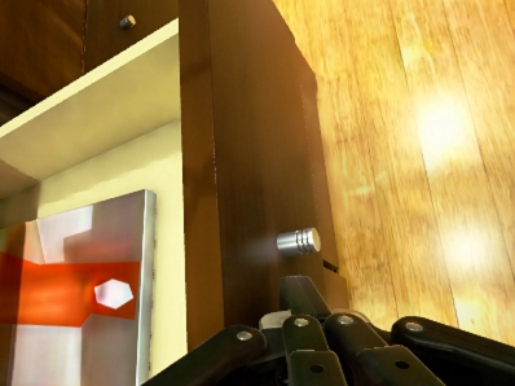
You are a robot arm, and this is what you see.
Q1. L/R offset to the spot at x=57, y=20 from the tips?
A1. left by 0.193 meters

Q2. L/R offset to the spot at x=34, y=161 from the tips?
A2. left by 0.198 meters

Q3. How far forward until the jaws are level with the spot at x=57, y=20?
A3. 0.328 meters

Q4. How far must the jaws travel forward to reach the level of the spot at x=34, y=161?
A4. 0.235 meters

